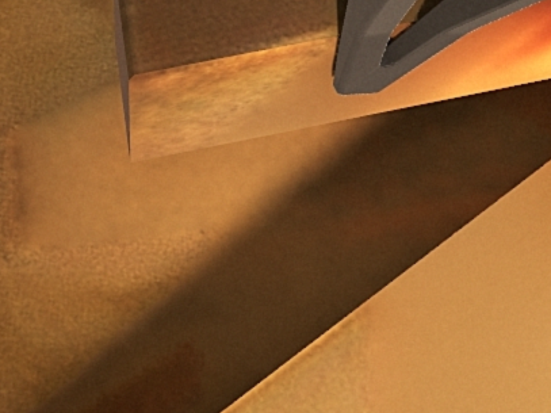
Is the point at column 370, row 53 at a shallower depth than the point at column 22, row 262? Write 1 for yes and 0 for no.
1
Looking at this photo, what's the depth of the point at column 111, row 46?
0.56 m or so.
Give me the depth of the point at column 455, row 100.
About 0.56 m.
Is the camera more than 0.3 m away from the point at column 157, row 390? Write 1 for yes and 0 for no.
1
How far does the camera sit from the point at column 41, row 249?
Somewhere near 0.53 m.
